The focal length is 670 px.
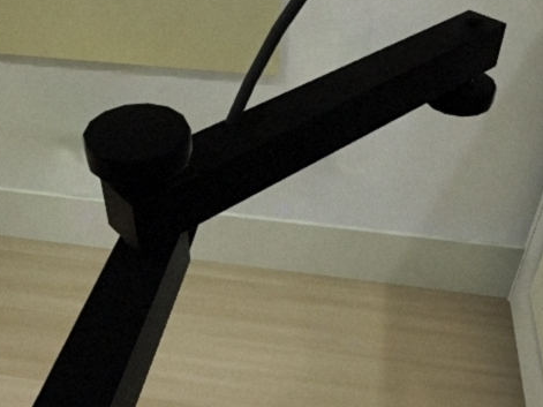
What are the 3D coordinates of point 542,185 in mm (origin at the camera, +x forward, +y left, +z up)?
(1420, -563, 38)

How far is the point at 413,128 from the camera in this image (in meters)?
1.38

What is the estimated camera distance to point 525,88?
1.29 metres

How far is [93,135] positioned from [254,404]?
4.148 ft

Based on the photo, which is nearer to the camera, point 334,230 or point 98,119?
point 98,119

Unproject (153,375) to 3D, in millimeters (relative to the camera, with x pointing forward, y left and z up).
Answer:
(1428, 254, -371)

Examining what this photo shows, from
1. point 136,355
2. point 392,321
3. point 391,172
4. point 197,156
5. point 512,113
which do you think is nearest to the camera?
point 136,355

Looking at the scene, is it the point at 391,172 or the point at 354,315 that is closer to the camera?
the point at 391,172

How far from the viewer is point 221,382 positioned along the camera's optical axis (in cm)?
141.9

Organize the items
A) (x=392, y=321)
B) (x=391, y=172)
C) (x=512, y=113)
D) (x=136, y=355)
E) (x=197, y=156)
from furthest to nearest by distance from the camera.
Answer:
(x=392, y=321)
(x=391, y=172)
(x=512, y=113)
(x=197, y=156)
(x=136, y=355)

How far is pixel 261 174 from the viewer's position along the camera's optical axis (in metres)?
0.23

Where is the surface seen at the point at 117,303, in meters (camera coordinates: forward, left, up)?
(0.196, 0.046, -0.030)

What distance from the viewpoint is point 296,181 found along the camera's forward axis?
1.51m

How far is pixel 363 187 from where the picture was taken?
1.50m

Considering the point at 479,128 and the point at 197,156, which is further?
the point at 479,128

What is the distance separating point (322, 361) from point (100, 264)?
619 millimetres

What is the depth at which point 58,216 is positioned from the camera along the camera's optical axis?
1.68 m

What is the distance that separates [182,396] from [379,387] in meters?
0.42

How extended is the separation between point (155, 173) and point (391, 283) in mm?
1509

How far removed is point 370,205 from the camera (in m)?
1.52

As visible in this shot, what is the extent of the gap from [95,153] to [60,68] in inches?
52.23

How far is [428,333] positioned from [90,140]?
1439 mm

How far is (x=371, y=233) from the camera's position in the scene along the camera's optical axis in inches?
61.29
